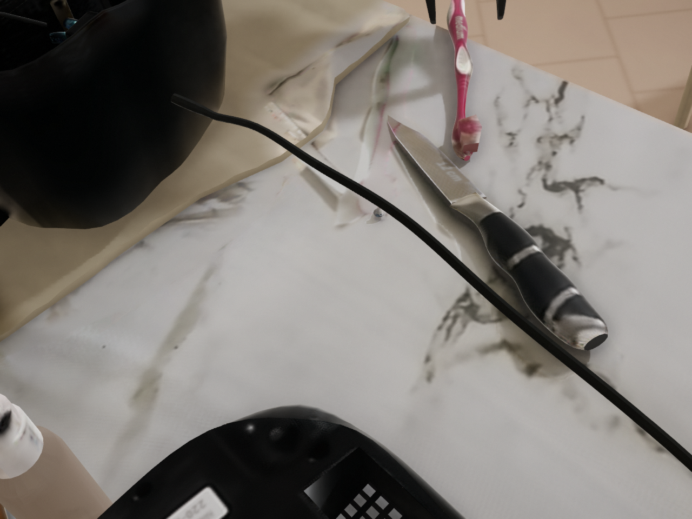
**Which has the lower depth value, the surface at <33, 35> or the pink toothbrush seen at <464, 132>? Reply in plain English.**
Of the two, the surface at <33, 35> and the pink toothbrush seen at <464, 132>, the one nearest the camera is the surface at <33, 35>.

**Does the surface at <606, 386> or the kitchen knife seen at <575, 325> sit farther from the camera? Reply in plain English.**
Between the surface at <606, 386> and the kitchen knife seen at <575, 325>, the greater distance from the camera belongs to the kitchen knife seen at <575, 325>.

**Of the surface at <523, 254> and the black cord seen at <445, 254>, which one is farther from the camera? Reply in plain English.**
Of the black cord seen at <445, 254> and the surface at <523, 254>, the one with the larger depth is the surface at <523, 254>.

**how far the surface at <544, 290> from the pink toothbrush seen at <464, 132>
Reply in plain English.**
The vector from the surface at <544, 290> to the pink toothbrush seen at <464, 132> has a length of 134 mm.

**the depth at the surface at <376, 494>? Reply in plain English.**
The surface at <376, 494> lies at roughly 342 mm from the camera.

